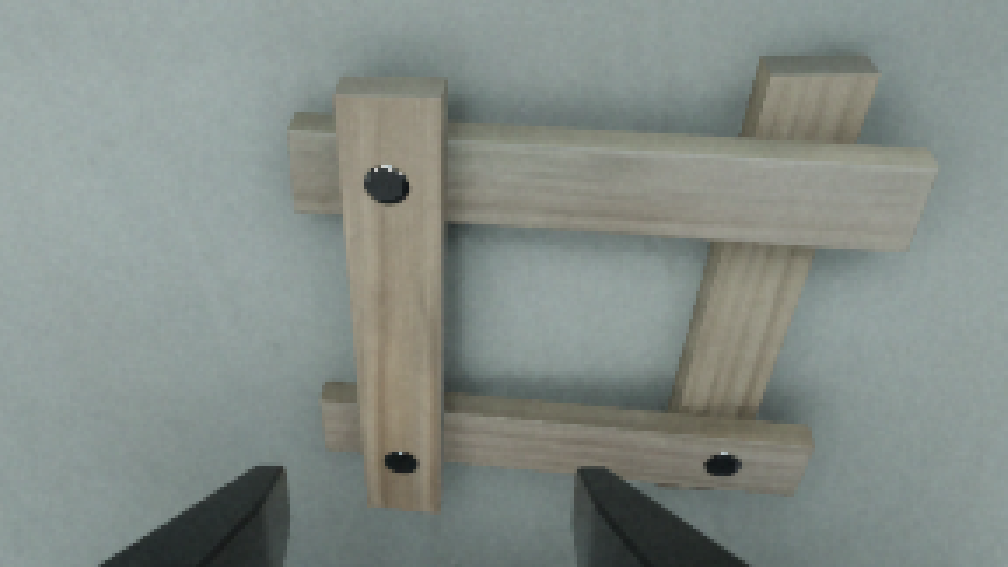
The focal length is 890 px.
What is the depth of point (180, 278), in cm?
18.7
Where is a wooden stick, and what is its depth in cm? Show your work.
Pixel: (771, 470)
Endpoints: (444, 426), (808, 461)
Span in the image = sqrt((808 - 444)^2 + (461 - 426)^2) = 366 px
Actual span: about 8.0 cm
Distance = focal length * actual span / span in the image = 890 * 8.0 / 366 = 19.5 cm
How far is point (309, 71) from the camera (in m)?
0.155
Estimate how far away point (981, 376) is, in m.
0.201
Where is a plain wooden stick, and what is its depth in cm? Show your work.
Pixel: (729, 194)
Endpoints: (448, 172), (927, 201)
Span in the image = sqrt((927 - 448)^2 + (201 - 172)^2) = 480 px
Actual span: about 8.1 cm
Distance = focal length * actual span / span in the image = 890 * 8.1 / 480 = 15.0 cm
